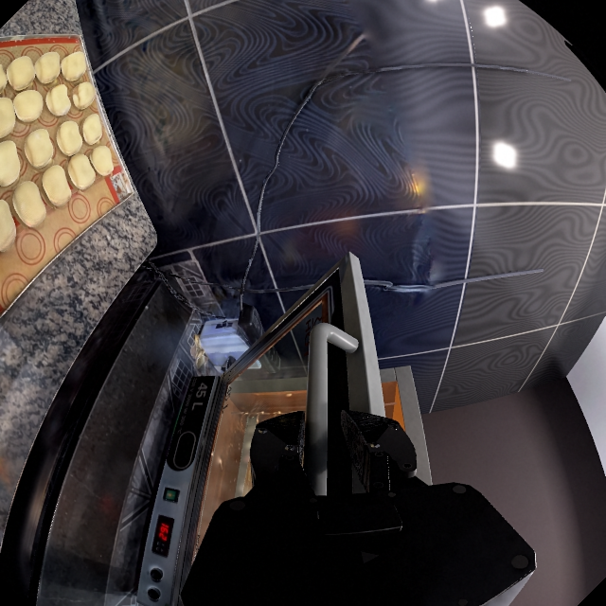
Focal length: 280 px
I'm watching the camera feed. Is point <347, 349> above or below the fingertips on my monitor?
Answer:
Point <347, 349> appears above the fingertips in the photo.
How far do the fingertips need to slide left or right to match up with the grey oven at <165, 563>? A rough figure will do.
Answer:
My estimate is 24cm to the left.
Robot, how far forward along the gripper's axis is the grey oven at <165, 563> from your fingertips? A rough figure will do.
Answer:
About 8cm.
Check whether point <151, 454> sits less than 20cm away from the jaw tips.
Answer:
No.
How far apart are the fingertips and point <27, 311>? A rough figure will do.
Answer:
approx 36cm
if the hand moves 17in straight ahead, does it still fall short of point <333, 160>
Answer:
No.
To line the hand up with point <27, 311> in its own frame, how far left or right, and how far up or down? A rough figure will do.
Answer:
In the tool frame, pointing the fingers straight at point <27, 311> calls for a shift of 35cm to the left and 7cm up.
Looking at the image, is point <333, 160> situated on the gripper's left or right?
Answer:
That's right.
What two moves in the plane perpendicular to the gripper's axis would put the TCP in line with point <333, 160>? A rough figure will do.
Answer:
The gripper should go 4cm to the right and 33cm up.
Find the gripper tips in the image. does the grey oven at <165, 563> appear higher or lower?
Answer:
In the image, the grey oven at <165, 563> appears lower than the gripper tips.
